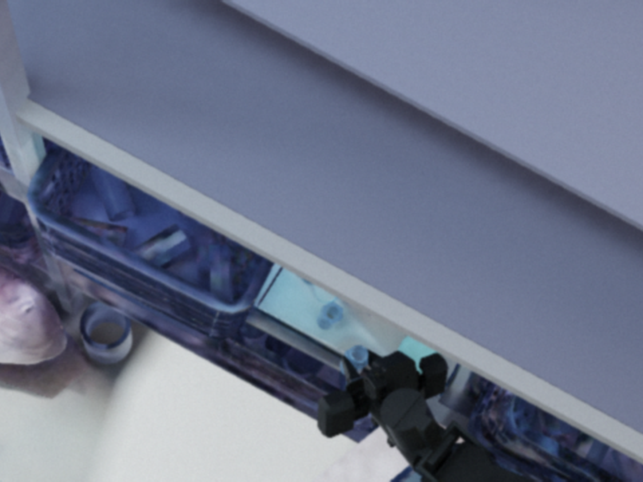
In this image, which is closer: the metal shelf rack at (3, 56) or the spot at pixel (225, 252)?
The metal shelf rack at (3, 56)
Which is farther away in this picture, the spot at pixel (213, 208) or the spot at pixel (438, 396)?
The spot at pixel (438, 396)
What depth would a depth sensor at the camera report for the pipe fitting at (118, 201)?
1.59m
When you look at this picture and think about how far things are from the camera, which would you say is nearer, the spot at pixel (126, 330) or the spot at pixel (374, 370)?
The spot at pixel (374, 370)
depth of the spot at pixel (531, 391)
1.22m
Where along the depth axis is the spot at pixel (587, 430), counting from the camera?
1.23m
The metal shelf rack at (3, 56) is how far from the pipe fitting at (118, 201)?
0.52m
